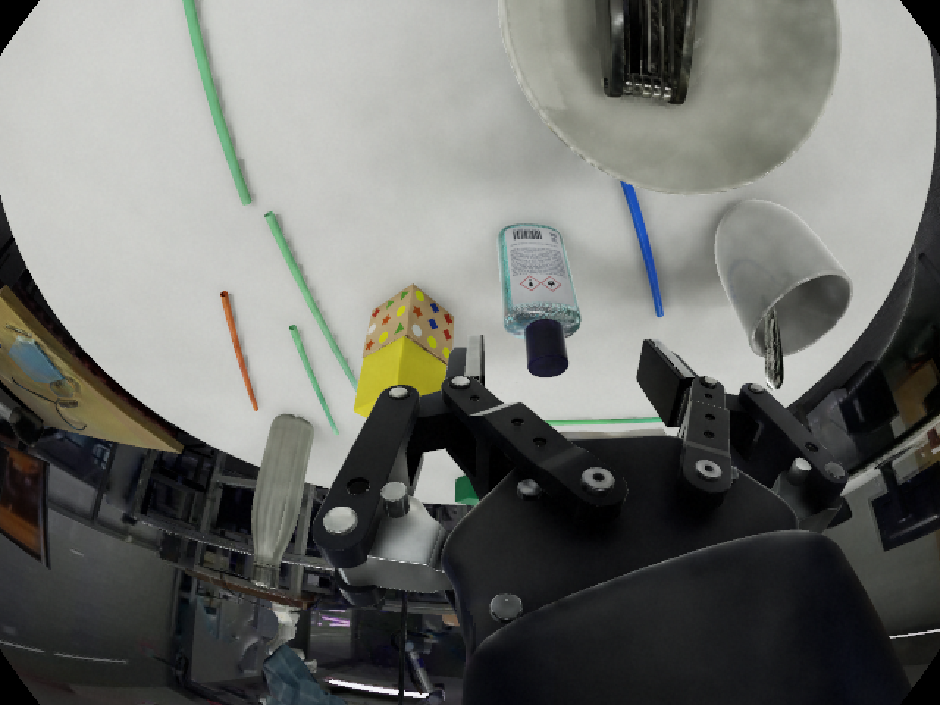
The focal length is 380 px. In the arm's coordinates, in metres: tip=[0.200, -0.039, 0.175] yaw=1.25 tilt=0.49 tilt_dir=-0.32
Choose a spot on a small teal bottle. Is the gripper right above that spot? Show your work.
Small teal bottle: pixel (535, 281)
Spot straight below the gripper: (530, 198)
Gap right in the picture ≈ -0.002 m
Gap up in the picture ≈ -0.020 m
Picture right, in the arm's axes = (cos(yaw), sin(yaw)) = (cos(1.25), sin(1.25)) = (0.315, 0.949)
Picture up, in the arm's axes = (-sin(yaw), cos(yaw)) = (-0.949, 0.315)
Move = gap right × picture right + gap up × picture up = -0.002 × (0.315, 0.949) + (-0.020) × (-0.949, 0.315) = (0.018, -0.008) m
Goal = tip + move = (0.200, -0.039) + (0.018, -0.008) = (0.218, -0.047) m
Distance to move = √(0.018² + (-0.008)²) = 0.01970 m
Lined up (within 0.02 m)? 0.01970 < 0.02, so yes
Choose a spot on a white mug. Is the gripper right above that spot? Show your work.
White mug: pixel (776, 241)
Spot straight below the gripper: (530, 198)
Gap right in the picture ≈ 0.154 m
Gap up in the picture ≈ 0.029 m (measured in the arm's xy plane; from this camera angle, the point appears below the landing spot)
Picture right, in the arm's axes = (cos(yaw), sin(yaw)) = (cos(1.25), sin(1.25)) = (0.315, 0.949)
Picture up, in the arm's axes = (-sin(yaw), cos(yaw)) = (-0.949, 0.315)
Move = gap right × picture right + gap up × picture up = 0.154 × (0.315, 0.949) + 0.029 × (-0.949, 0.315) = (0.021, 0.155) m
Goal = tip + move = (0.200, -0.039) + (0.021, 0.155) = (0.221, 0.116) m
Distance to move = √(0.021² + 0.155²) = 0.156 m
Lined up (within 0.02 m)? 0.156 ≥ 0.02, so no
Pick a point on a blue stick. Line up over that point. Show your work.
Blue stick: pixel (658, 306)
Spot straight below the gripper: (530, 198)
Gap right in the picture ≈ 0.127 m
Gap up in the picture ≈ -0.095 m
Picture right, in the arm's axes = (cos(yaw), sin(yaw)) = (cos(1.25), sin(1.25)) = (0.315, 0.949)
Picture up, in the arm's axes = (-sin(yaw), cos(yaw)) = (-0.949, 0.315)
Move = gap right × picture right + gap up × picture up = 0.127 × (0.315, 0.949) + (-0.095) × (-0.949, 0.315) = (0.130, 0.091) m
Goal = tip + move = (0.200, -0.039) + (0.130, 0.091) = (0.330, 0.052) m
Distance to move = √(0.130² + 0.091²) = 0.159 m
Lined up already (within 0.02 m)? 0.159 ≥ 0.02, so no
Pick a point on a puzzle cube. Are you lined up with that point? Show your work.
Puzzle cube: pixel (423, 325)
Spot straight below the gripper: (530, 198)
Gap right in the picture ≈ -0.079 m
Gap up in the picture ≈ -0.094 m
Picture right, in the arm's axes = (cos(yaw), sin(yaw)) = (cos(1.25), sin(1.25)) = (0.315, 0.949)
Picture up, in the arm's axes = (-sin(yaw), cos(yaw)) = (-0.949, 0.315)
Move = gap right × picture right + gap up × picture up = -0.079 × (0.315, 0.949) + (-0.094) × (-0.949, 0.315) = (0.064, -0.105) m
Goal = tip + move = (0.200, -0.039) + (0.064, -0.105) = (0.264, -0.144) m
Distance to move = √(0.064² + (-0.105)²) = 0.123 m
Lined up (within 0.02 m)? 0.123 ≥ 0.02, so no
